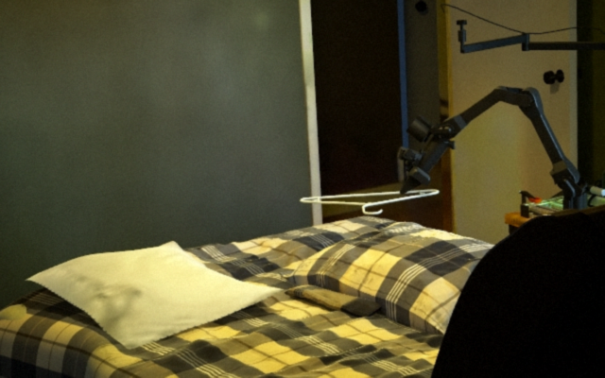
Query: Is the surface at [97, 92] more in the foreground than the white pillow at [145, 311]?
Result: no
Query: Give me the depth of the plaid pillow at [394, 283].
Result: about 13.5 feet
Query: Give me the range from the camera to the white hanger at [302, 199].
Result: about 15.3 feet
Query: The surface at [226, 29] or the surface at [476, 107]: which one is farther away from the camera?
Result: the surface at [226, 29]
